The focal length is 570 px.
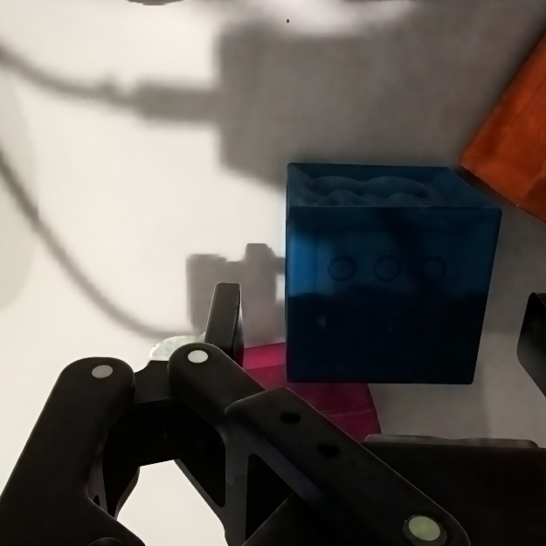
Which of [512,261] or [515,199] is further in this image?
[512,261]

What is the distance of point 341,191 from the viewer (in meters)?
0.169

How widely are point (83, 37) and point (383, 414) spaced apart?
0.592ft

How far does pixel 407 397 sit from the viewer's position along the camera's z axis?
236mm

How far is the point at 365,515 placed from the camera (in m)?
0.076

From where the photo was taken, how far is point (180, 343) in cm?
13.1

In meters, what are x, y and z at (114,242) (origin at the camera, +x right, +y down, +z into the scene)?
(-0.058, -0.011, 0.209)

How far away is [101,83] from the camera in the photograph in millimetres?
187

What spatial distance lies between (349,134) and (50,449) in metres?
0.141

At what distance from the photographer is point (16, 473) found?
0.085m

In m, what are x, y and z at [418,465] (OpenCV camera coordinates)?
(0.023, 0.031, 0.094)

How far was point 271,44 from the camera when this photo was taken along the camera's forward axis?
182 millimetres

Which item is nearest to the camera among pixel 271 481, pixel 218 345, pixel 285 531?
pixel 285 531

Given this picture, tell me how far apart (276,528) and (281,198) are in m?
0.136

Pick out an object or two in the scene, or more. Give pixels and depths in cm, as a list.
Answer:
- blue block (381,302): 16.4 cm

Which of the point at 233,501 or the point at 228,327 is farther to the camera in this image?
the point at 228,327

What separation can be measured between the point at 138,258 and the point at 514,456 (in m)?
0.151

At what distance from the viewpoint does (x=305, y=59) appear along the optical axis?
18.4 cm
